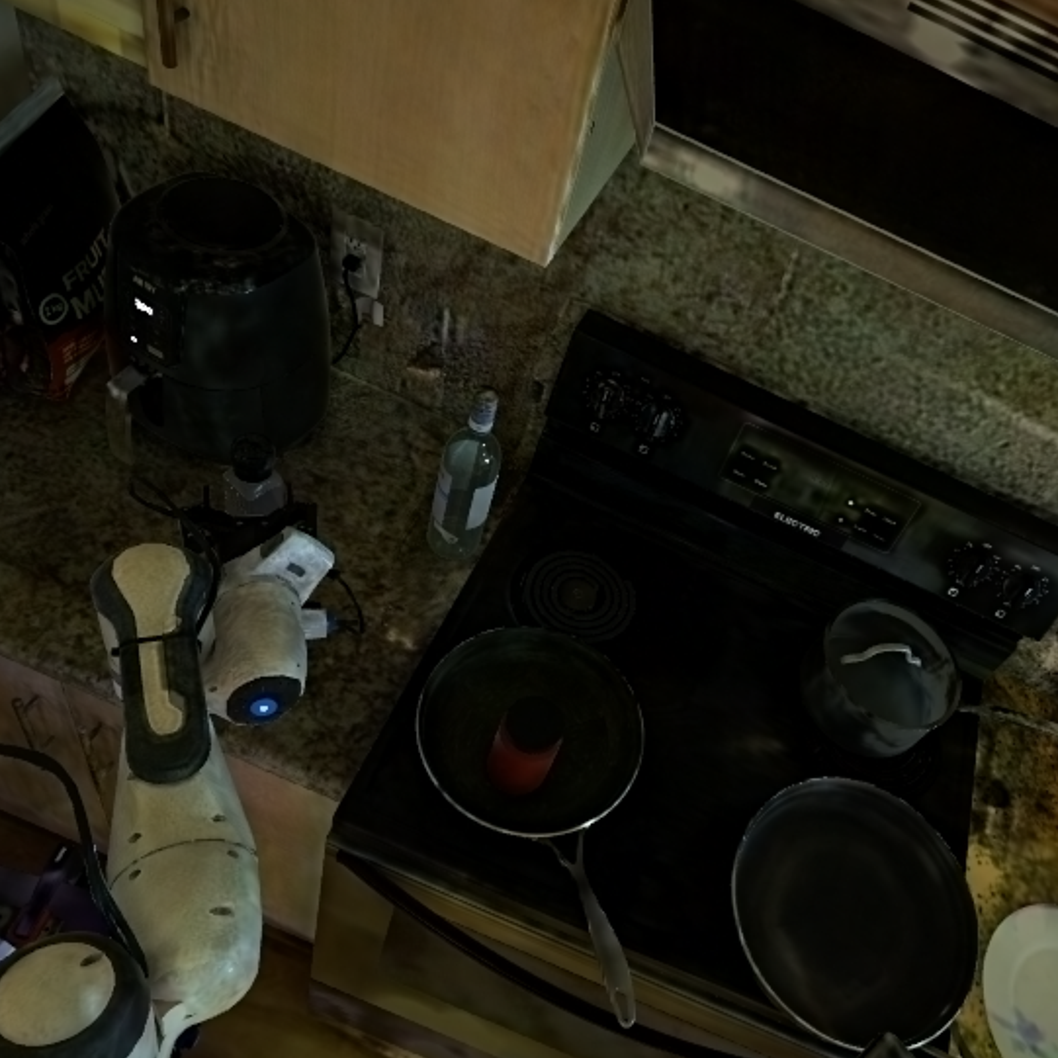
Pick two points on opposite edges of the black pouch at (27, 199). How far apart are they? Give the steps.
Physical size ≈ 39.8 cm
Opposite edges: (4, 389), (41, 84)
Size in pixels = √((41 - 4)² + (389 - 84)²) = 307 px
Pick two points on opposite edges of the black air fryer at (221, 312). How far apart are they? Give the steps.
Physical size ≈ 25.6 cm
Opposite edges: (174, 379), (292, 213)
Size in pixels = √((292 - 174)² + (379 - 213)²) = 204 px
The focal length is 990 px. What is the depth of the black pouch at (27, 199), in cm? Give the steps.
Distance = focal length × physical size / size in pixels = 990 × 39.8 / 307 = 128.3 cm
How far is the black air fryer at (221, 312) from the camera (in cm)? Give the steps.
Distance = focal length × physical size / size in pixels = 990 × 25.6 / 204 = 124.2 cm
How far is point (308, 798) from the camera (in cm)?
131.1
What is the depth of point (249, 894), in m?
0.783
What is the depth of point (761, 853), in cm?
121.8
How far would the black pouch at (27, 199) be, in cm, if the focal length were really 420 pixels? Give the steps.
Distance = focal length × physical size / size in pixels = 420 × 39.8 / 307 = 54.4 cm
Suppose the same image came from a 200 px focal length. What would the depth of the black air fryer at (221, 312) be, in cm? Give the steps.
Distance = focal length × physical size / size in pixels = 200 × 25.6 / 204 = 25.1 cm
